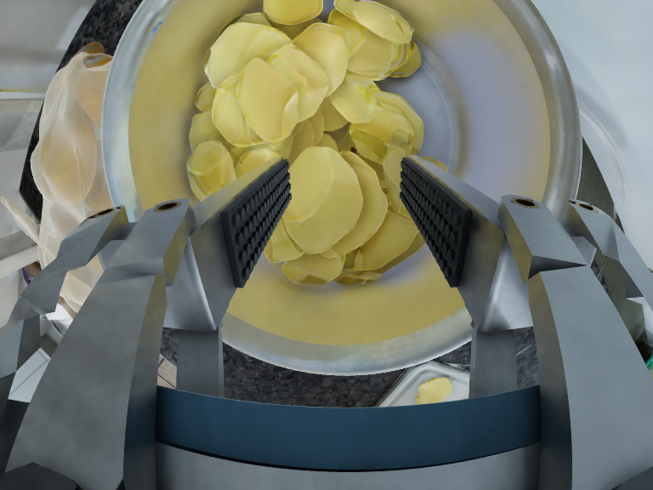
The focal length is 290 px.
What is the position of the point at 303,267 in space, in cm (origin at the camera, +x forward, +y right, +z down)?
(21.9, -1.8, 1.7)

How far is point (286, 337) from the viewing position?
0.560 feet

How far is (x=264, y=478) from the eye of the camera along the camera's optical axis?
14 millimetres

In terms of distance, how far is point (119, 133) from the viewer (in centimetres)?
13.1

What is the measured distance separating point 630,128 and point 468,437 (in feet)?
0.98

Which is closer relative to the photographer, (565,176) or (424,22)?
(565,176)

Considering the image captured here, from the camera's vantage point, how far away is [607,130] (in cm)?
16.7

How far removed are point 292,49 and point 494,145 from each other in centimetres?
15.7

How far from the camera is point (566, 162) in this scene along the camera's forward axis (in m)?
0.11

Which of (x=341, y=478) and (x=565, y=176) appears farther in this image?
(x=565, y=176)

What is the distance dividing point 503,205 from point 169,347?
39.8cm

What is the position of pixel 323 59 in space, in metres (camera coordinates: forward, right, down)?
(0.172, -0.002, -0.128)

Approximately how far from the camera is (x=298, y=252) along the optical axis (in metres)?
0.21

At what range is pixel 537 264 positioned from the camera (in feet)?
0.09

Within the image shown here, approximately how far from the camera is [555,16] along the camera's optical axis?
123 millimetres

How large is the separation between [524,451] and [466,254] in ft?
0.17

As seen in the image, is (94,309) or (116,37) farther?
(116,37)

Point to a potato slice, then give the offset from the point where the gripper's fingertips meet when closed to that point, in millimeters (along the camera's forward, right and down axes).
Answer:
(261, 86), offset (36, -51, -72)
